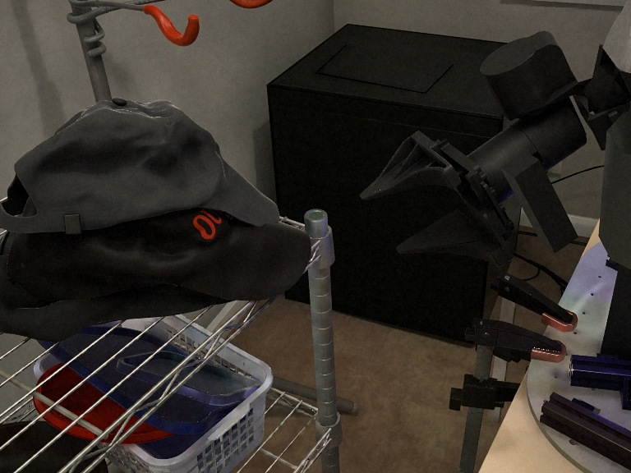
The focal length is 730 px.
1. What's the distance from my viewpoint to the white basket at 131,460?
0.87 meters
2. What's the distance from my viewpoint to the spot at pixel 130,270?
0.66 meters
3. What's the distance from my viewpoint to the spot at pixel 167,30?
1.01 meters
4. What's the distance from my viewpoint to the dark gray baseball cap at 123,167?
0.66 meters
